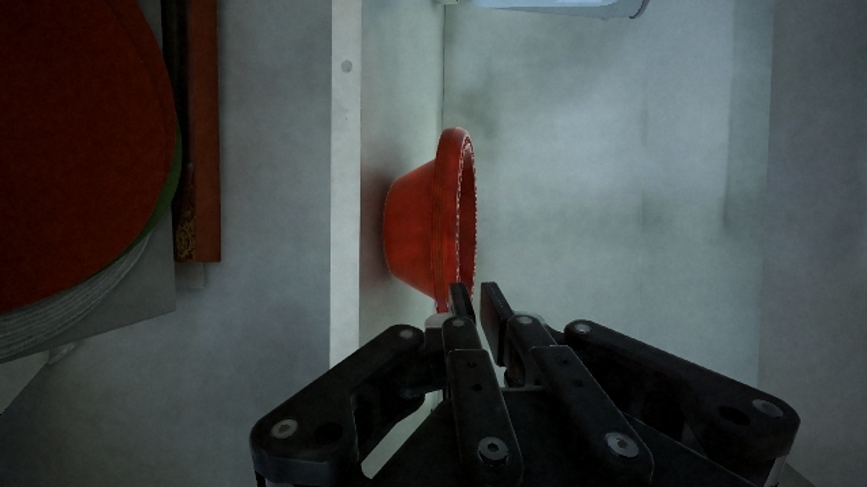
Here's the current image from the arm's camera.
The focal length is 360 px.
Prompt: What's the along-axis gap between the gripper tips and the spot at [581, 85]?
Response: About 335 mm, forward only.

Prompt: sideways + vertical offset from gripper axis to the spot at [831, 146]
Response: Go 373 mm right and 69 mm up.

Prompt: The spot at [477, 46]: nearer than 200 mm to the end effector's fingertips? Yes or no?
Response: no

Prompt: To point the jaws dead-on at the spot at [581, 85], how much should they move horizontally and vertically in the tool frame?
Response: Adjust 193 mm right and 141 mm up.

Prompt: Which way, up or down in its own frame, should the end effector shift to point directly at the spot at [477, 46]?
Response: Go up.

